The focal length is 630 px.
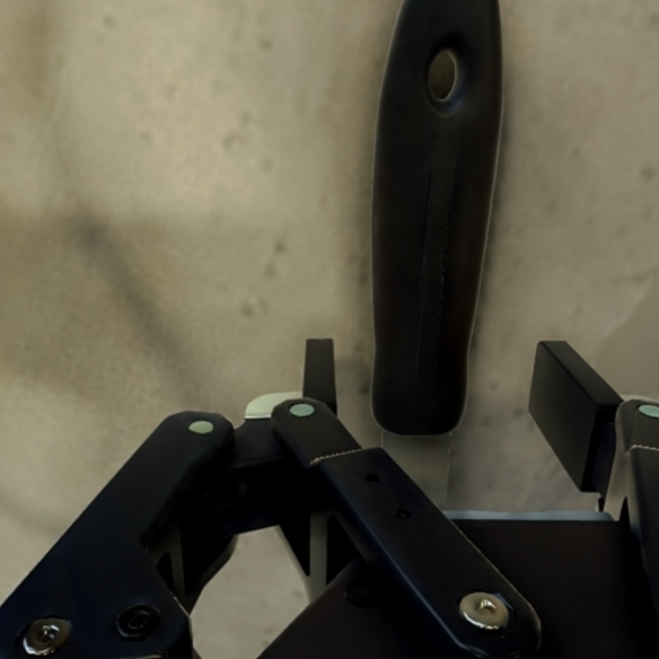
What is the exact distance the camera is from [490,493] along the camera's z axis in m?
0.208

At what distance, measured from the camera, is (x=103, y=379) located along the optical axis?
18.9 centimetres

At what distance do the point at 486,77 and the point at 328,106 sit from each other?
0.137 ft

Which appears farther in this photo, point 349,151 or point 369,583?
point 349,151

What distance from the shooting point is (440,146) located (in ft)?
0.491

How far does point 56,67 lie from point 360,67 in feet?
0.254

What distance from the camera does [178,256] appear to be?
177mm

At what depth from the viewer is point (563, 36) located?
161 millimetres

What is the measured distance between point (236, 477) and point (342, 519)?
3.0 cm

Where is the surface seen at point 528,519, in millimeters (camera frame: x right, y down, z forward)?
(30, 29, 96)

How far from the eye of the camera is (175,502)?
95mm

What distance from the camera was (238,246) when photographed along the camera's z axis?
17.7 centimetres

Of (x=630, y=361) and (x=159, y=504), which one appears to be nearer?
(x=159, y=504)

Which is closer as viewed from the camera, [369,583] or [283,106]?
[369,583]

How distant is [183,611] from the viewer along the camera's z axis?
7.4 cm

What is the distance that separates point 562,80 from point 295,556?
136mm

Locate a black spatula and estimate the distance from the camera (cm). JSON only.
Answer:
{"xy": [456, 149], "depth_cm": 15.0}

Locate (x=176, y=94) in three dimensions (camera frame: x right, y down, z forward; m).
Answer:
(-0.040, -0.061, 0.163)
